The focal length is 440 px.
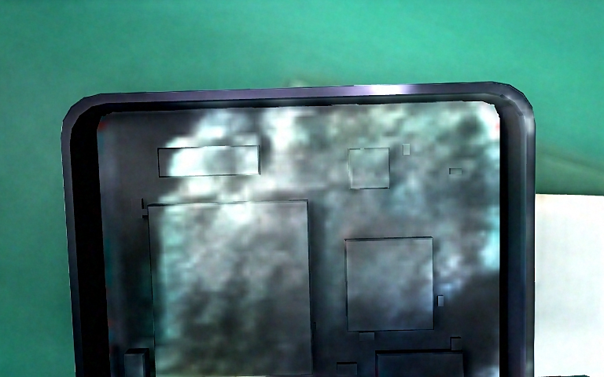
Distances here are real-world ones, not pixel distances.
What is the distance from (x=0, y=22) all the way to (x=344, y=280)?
0.126 meters

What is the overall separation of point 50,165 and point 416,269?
0.112 metres

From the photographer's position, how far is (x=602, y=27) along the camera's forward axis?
0.411 ft

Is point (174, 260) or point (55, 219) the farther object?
point (55, 219)

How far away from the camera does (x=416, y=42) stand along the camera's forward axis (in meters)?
0.126

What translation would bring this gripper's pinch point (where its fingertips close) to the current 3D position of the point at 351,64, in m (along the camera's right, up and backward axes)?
(0.013, 0.081, -0.040)

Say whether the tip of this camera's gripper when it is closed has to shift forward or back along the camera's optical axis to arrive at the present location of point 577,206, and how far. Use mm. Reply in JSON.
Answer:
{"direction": "forward", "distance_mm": 39}

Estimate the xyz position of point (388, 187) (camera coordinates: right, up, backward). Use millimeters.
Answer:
(15, 0, -74)

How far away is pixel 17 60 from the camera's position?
12.8 centimetres

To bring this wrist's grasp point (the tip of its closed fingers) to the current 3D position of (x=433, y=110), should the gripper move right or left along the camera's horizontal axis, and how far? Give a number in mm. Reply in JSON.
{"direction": "right", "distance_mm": 21}

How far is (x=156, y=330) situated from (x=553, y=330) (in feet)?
0.374

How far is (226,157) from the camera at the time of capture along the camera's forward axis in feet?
0.239

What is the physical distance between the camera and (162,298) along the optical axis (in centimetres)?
7.4

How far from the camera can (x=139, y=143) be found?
2.94 inches

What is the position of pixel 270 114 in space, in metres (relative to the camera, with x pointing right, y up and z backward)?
(-0.005, 0.013, -0.074)

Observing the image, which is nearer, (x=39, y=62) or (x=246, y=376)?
(x=246, y=376)

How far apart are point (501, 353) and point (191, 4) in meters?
0.118

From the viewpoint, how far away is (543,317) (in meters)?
0.128

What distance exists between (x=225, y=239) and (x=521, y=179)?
50 millimetres

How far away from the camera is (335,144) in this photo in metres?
0.074

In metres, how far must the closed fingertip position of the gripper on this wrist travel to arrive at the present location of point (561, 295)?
0.086

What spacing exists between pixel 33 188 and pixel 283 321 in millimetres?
98

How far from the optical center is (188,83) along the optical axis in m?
0.128

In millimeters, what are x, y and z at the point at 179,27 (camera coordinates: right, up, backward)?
(-36, 47, -127)

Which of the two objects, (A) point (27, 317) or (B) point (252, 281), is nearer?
(B) point (252, 281)
